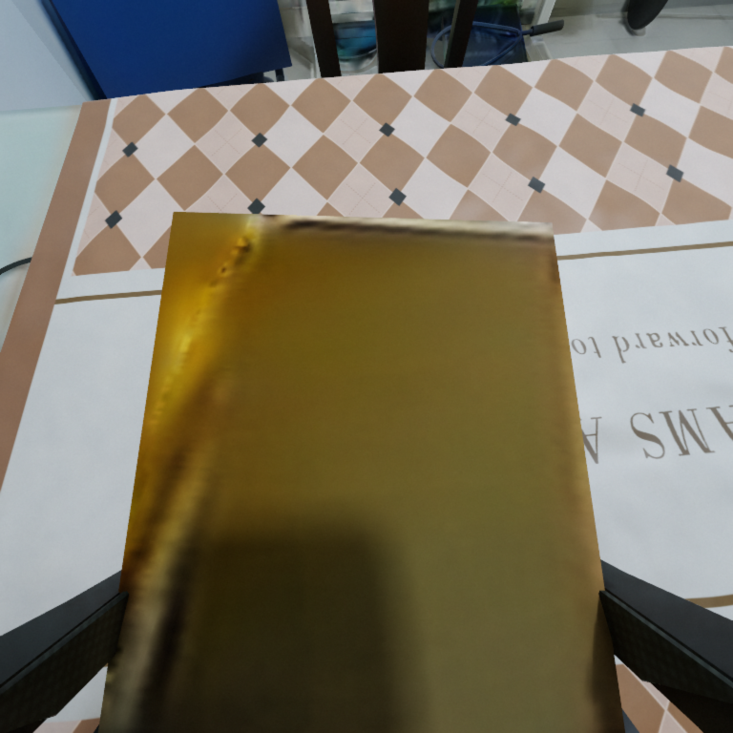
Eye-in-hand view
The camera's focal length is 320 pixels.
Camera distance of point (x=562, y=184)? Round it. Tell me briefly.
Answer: I'd estimate 28cm.
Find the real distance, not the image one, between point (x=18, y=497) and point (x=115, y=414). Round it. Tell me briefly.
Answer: Estimated: 7cm.
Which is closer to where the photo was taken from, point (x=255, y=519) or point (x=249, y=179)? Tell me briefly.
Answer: point (x=255, y=519)
